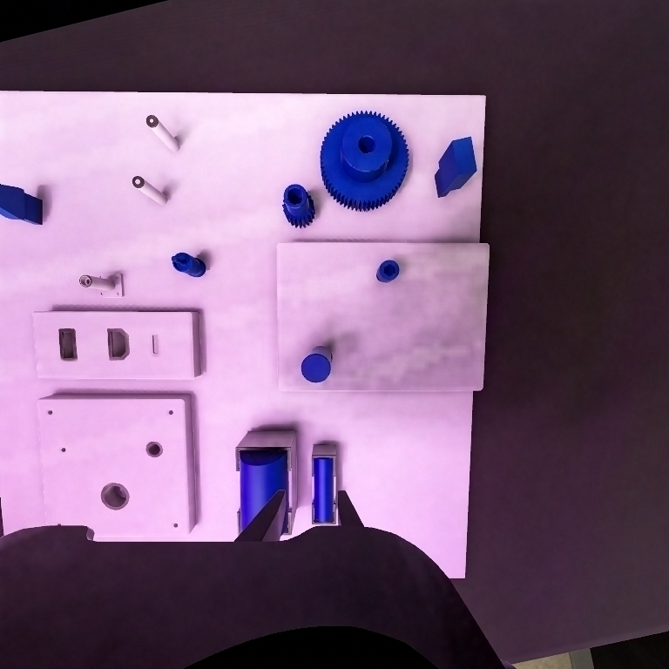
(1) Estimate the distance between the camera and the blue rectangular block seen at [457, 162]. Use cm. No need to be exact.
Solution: 12 centimetres.
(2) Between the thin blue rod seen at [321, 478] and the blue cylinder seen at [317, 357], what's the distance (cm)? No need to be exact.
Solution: 10 centimetres or so.
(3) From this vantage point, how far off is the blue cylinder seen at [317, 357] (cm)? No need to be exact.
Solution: Roughly 11 centimetres from the viewpoint.
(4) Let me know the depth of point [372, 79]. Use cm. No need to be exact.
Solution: 15 centimetres, roughly.
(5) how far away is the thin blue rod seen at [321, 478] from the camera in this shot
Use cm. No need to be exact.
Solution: 14 centimetres or so.
